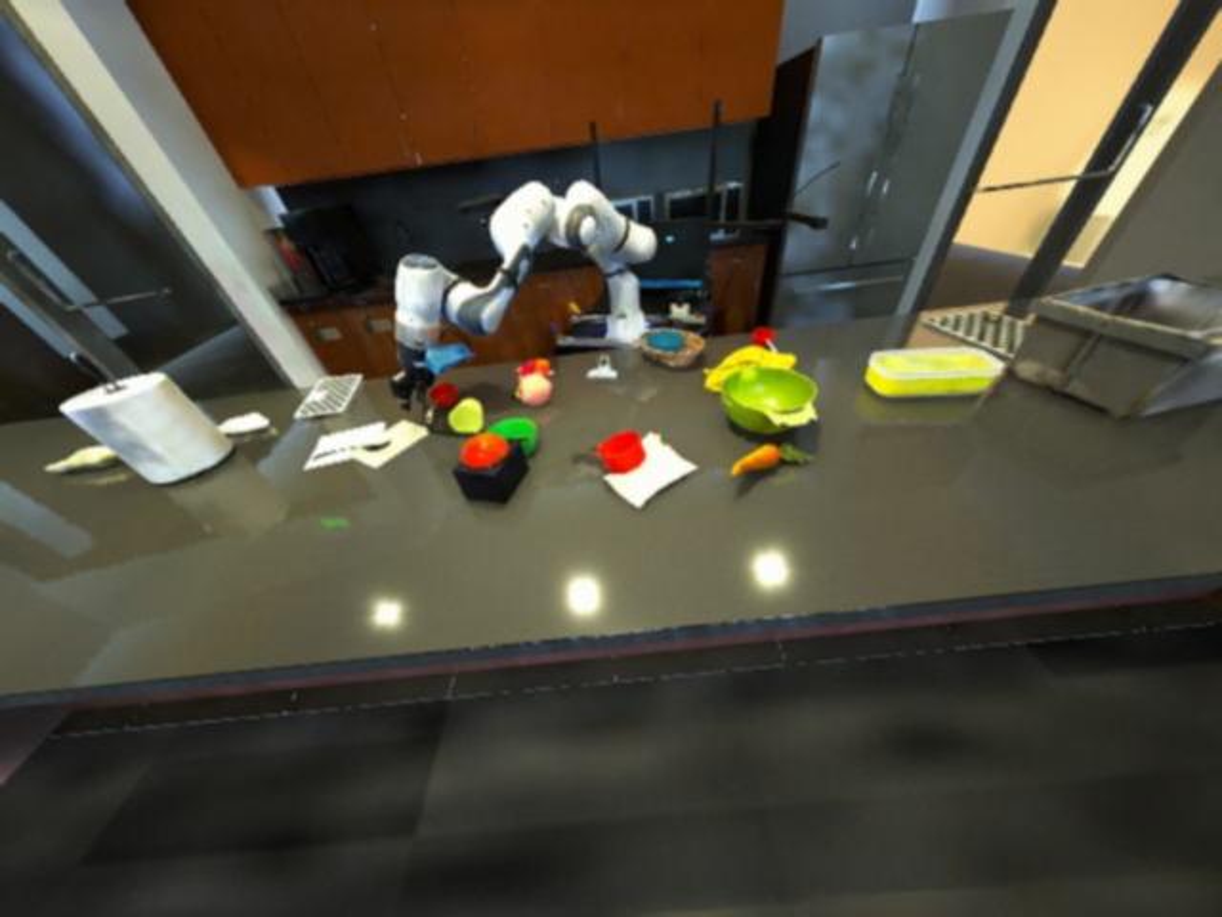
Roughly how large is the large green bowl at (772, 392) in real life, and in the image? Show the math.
Physical span ≈ 19.6 cm
Opposite edges: (721, 399), (815, 399)
Span in pixels = 815 - 721 = 94 px
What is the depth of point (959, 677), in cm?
116.0
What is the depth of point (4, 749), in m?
1.224
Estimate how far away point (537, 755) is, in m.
1.119
